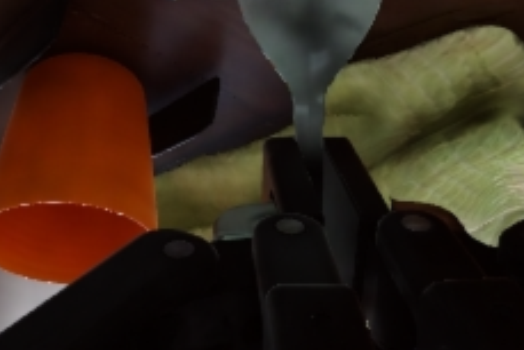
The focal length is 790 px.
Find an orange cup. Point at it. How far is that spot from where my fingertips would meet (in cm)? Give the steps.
Where the fingertips would meet: at (302, 175), depth ≈ 17.4 cm
Orange cup: at (90, 165), depth ≈ 31.2 cm
Forward = object depth - fingertip depth = 31.2 - 17.4 = 13.8 cm
Right of the fingertips ≈ -6.9 cm
Down from the fingertips ≈ 1.1 cm
Total distance = sqrt(forward^2 + right^2 + down^2) = sqrt(13.8^2 + (-6.9)^2 + 1.1^2) = 15.5 cm
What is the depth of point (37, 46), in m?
0.316
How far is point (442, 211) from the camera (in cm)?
14.3
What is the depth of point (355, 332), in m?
0.095
